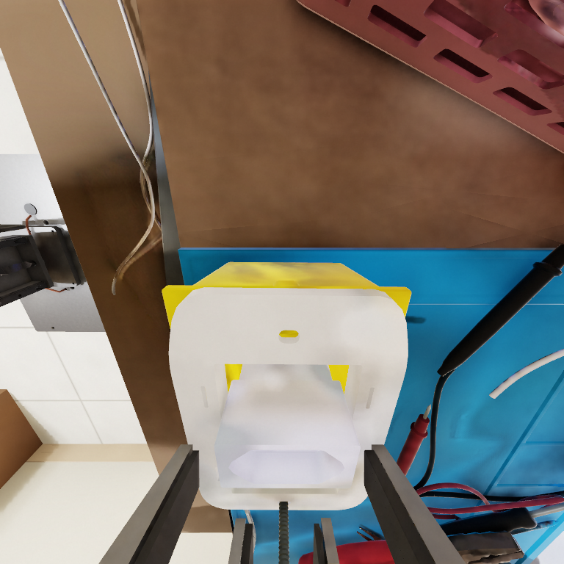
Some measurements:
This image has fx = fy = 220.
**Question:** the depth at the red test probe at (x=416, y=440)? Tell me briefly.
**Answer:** Estimated at 144 mm.

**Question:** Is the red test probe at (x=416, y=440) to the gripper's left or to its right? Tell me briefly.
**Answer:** Right.

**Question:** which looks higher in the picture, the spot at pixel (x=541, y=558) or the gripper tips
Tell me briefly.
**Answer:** In the picture, the gripper tips appear higher than the spot at pixel (x=541, y=558).

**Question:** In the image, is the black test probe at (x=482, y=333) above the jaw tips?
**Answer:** Yes.

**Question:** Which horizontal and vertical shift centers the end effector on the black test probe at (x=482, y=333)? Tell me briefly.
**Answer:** Adjust 102 mm right and 35 mm up.

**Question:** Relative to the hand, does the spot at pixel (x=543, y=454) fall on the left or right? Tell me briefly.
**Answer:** right

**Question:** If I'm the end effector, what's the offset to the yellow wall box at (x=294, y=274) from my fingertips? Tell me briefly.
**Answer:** You'd move 5 mm right, 64 mm up and 12 mm forward.

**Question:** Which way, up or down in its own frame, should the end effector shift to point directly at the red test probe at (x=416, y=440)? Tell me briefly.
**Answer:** The gripper should go down.

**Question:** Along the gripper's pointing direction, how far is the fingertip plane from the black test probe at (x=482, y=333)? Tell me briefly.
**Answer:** Roughly 40 mm ahead of the tips.

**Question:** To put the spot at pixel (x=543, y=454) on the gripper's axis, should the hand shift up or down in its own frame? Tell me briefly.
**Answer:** Go down.

